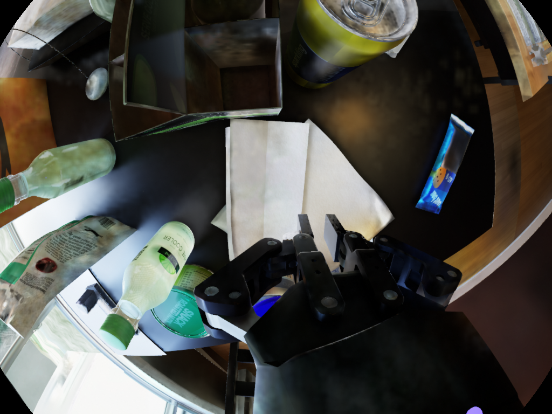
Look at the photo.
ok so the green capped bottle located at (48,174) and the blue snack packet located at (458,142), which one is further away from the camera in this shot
The blue snack packet.
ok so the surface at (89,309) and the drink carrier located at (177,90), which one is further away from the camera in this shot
The surface at (89,309).
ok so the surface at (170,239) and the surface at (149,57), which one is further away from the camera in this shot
The surface at (170,239).
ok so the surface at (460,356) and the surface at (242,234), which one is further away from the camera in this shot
The surface at (242,234).
